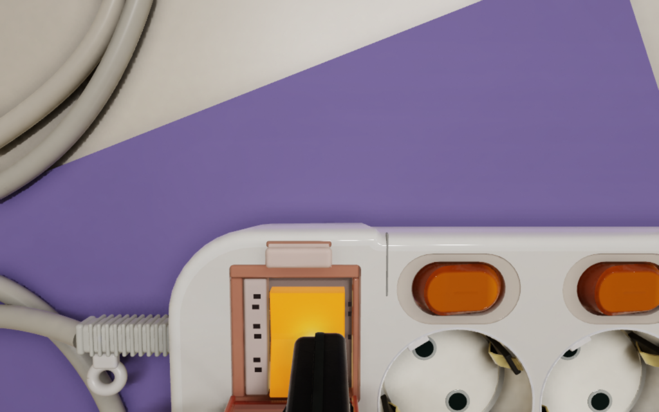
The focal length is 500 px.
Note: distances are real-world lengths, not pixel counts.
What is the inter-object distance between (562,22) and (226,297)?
0.433 feet

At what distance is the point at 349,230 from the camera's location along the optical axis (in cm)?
12.7

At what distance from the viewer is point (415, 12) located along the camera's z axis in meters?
0.158

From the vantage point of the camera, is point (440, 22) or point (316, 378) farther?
point (440, 22)

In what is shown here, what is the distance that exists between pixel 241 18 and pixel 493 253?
105mm

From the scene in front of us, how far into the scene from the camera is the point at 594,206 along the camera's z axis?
0.162 metres

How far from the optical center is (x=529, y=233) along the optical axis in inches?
5.01

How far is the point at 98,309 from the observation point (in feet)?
0.546

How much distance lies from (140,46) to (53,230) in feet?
0.219

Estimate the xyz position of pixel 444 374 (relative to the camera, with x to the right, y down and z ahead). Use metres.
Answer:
(0.034, 0.049, 0.145)

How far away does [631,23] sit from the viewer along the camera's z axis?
157mm

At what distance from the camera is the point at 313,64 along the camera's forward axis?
160 millimetres

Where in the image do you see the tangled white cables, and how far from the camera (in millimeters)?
[74,130], 155 millimeters

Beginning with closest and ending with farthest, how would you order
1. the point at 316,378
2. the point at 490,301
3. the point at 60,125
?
1. the point at 316,378
2. the point at 490,301
3. the point at 60,125

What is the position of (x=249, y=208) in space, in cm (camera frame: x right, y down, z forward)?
(-2.6, 0.1, 16.3)

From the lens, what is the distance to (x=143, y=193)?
0.533 ft

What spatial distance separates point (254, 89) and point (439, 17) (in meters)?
0.063

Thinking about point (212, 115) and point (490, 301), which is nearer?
point (490, 301)
